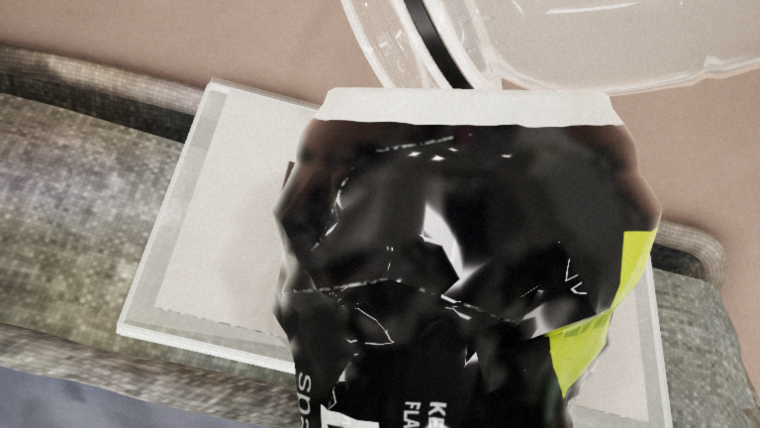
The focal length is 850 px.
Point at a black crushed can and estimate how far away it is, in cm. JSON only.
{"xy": [386, 198], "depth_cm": 12.0}
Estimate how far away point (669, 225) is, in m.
0.25
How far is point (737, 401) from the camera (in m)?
0.21
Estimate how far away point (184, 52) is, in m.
0.23
